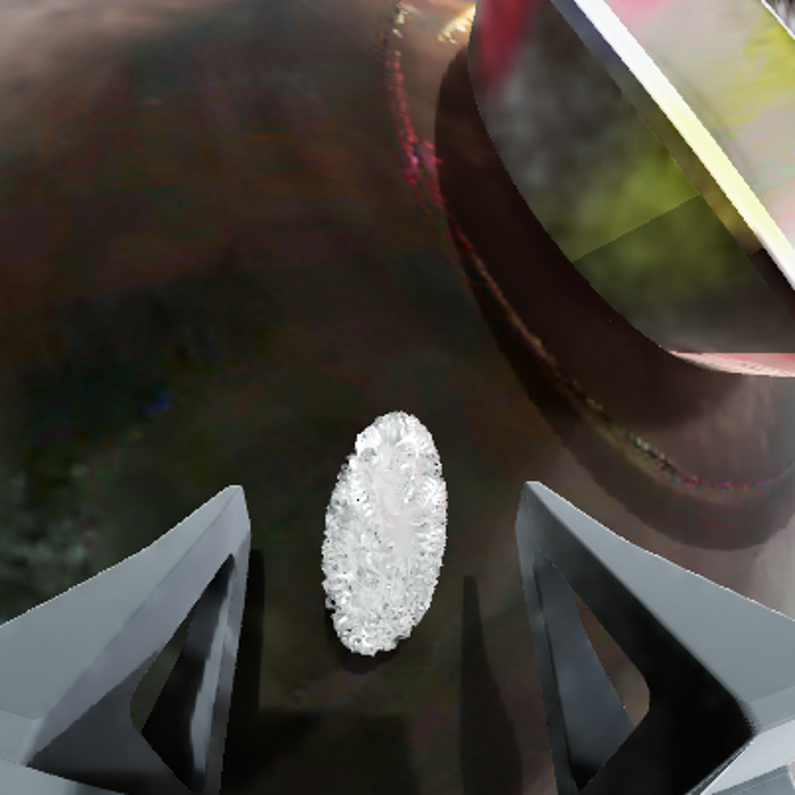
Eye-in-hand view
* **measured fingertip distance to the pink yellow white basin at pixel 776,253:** 10.8 centimeters
